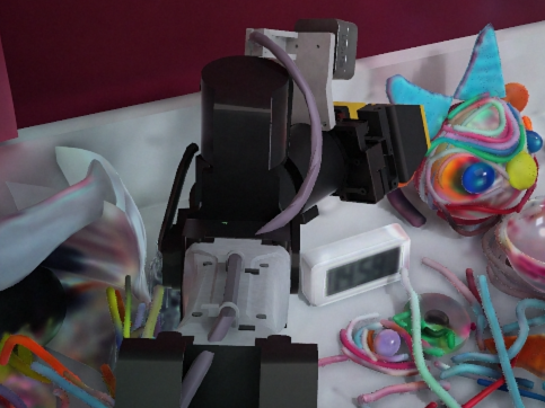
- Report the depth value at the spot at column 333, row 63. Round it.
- I'd say 34 inches.
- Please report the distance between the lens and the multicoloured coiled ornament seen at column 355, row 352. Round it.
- Depth: 37 inches.
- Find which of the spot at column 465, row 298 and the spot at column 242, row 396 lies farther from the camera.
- It would be the spot at column 465, row 298.
